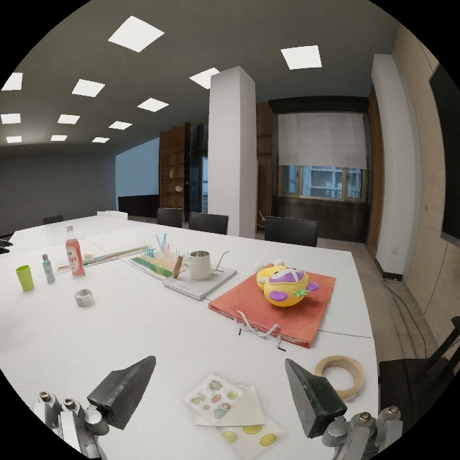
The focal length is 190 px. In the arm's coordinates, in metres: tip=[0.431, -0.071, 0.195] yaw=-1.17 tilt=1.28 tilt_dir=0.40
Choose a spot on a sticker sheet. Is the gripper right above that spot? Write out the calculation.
Sticker sheet: at (254, 434)
Where the gripper would land: (224, 432)
Gap right in the picture: about 0.042 m
Gap up in the picture: about -0.005 m
Picture right, in the arm's axes = (cos(yaw), sin(yaw)) = (cos(-1.17), sin(-1.17)) = (0.390, -0.921)
Picture up, in the arm's axes = (-sin(yaw), cos(yaw)) = (0.921, 0.390)
Move = gap right * picture right + gap up * picture up = 0.042 * (0.390, -0.921) + (-0.005) * (0.921, 0.390) = (0.012, -0.041) m
New position = tip + move = (0.431, -0.071) + (0.012, -0.041) = (0.443, -0.112) m
Distance to move = sqrt(0.012^2 + (-0.041)^2) = 0.043 m
Lined up (within 0.02 m)? 0.043 >= 0.02, so no
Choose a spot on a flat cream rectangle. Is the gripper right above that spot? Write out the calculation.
Flat cream rectangle: at (239, 410)
Where the gripper would land: (224, 432)
Gap right in the picture: about 0.022 m
Gap up in the picture: about 0.037 m
Picture right, in the arm's axes = (cos(yaw), sin(yaw)) = (cos(-1.17), sin(-1.17)) = (0.390, -0.921)
Picture up, in the arm's axes = (-sin(yaw), cos(yaw)) = (0.921, 0.390)
Move = gap right * picture right + gap up * picture up = 0.022 * (0.390, -0.921) + 0.037 * (0.921, 0.390) = (0.043, -0.006) m
New position = tip + move = (0.431, -0.071) + (0.043, -0.006) = (0.474, -0.077) m
Distance to move = sqrt(0.043^2 + (-0.006)^2) = 0.043 m
Lined up (within 0.02 m)? 0.043 >= 0.02, so no
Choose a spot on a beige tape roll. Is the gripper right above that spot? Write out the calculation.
Beige tape roll: at (348, 394)
Where the gripper would land: (224, 432)
Gap right in the picture: about 0.197 m
Gap up in the picture: about 0.025 m
Picture right, in the arm's axes = (cos(yaw), sin(yaw)) = (cos(-1.17), sin(-1.17)) = (0.390, -0.921)
Picture up, in the arm's axes = (-sin(yaw), cos(yaw)) = (0.921, 0.390)
Move = gap right * picture right + gap up * picture up = 0.197 * (0.390, -0.921) + 0.025 * (0.921, 0.390) = (0.100, -0.172) m
New position = tip + move = (0.431, -0.071) + (0.100, -0.172) = (0.531, -0.243) m
Distance to move = sqrt(0.100^2 + (-0.172)^2) = 0.199 m
Lined up (within 0.02 m)? 0.199 >= 0.02, so no
